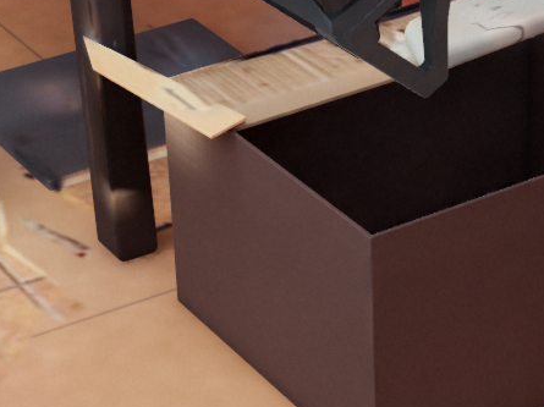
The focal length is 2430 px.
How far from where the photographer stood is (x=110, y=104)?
2736 mm

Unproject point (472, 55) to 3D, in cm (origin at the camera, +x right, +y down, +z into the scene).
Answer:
(21.6, -15.9, 262.2)

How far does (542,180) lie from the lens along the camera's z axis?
2.391 meters

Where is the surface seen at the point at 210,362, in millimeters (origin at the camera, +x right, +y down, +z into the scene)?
(-66, 173, 2638)

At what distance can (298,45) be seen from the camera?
106.00 inches

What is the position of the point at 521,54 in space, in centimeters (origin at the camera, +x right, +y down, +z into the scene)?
(29.5, -17.7, 288.2)

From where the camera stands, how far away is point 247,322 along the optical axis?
8.539ft

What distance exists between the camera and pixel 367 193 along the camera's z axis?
2.839m

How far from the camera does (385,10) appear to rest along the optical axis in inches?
39.84

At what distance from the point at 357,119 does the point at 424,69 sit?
1.723 m

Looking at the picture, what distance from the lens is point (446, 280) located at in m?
2.376

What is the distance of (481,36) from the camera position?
2.628 m

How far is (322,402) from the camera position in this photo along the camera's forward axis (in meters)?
2.496
